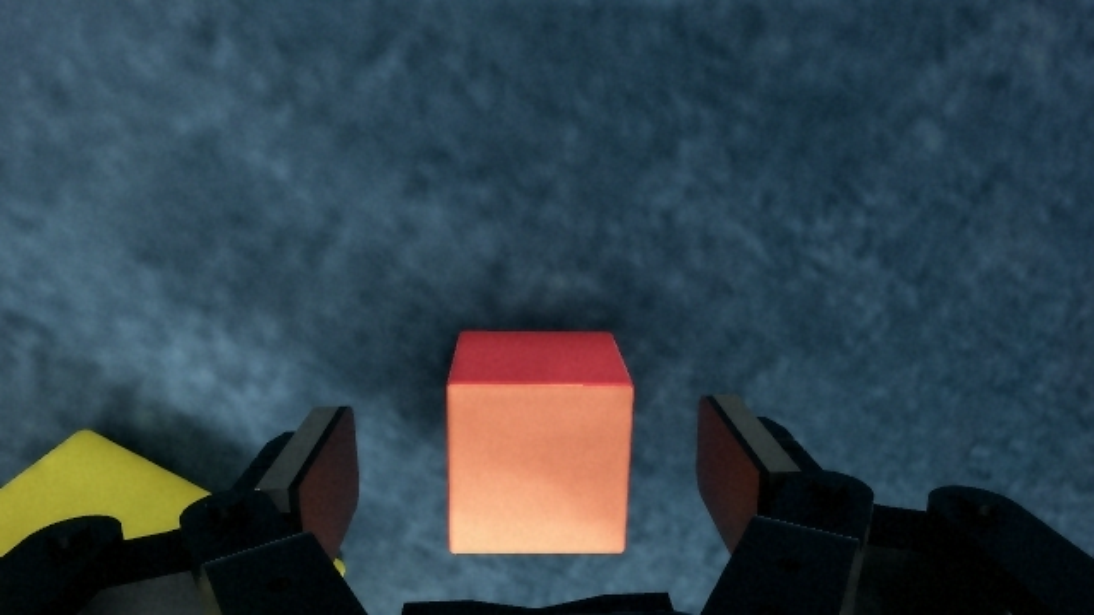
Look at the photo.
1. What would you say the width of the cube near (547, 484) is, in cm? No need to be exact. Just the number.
4
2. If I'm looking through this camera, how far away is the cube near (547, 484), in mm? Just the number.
148
